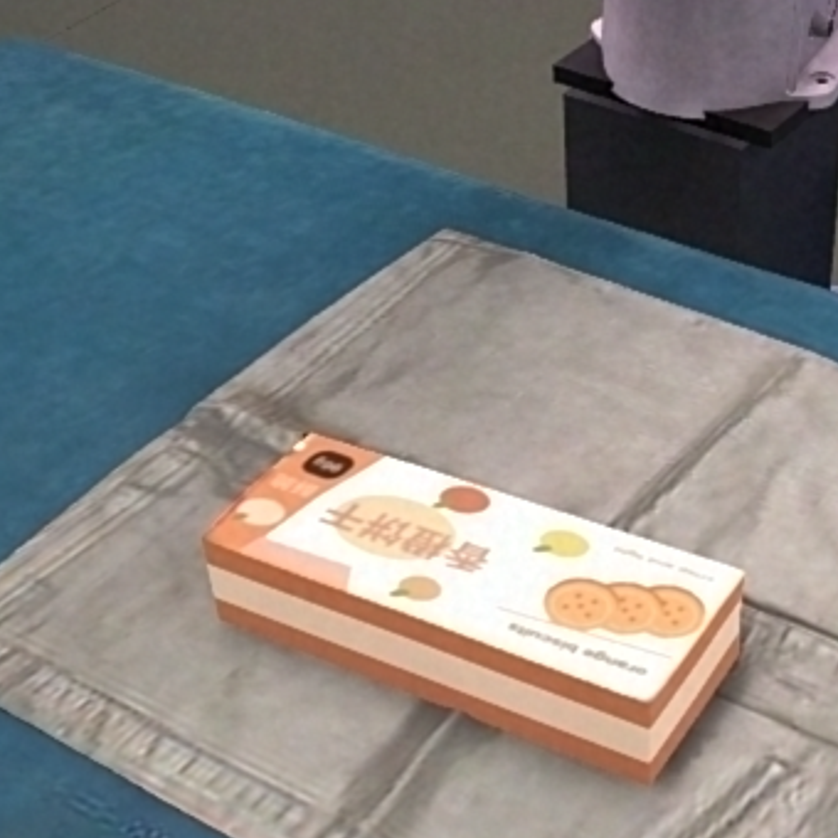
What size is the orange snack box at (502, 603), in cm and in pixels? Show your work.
Real size ≈ 23.2 cm
Endpoints: (236, 502), (717, 686)
Size in the image = sqrt((717 - 236)^2 + (686 - 502)^2) = 515 px
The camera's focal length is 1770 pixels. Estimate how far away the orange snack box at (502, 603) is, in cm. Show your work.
Distance = focal length * real size / size in the image = 1770 * 23.2 / 515 = 79.7 cm
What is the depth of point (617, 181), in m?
1.206
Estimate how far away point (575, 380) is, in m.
0.948
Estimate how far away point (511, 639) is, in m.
0.736
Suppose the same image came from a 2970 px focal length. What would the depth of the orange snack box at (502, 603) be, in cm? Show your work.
Distance = focal length * real size / size in the image = 2970 * 23.2 / 515 = 133.8 cm
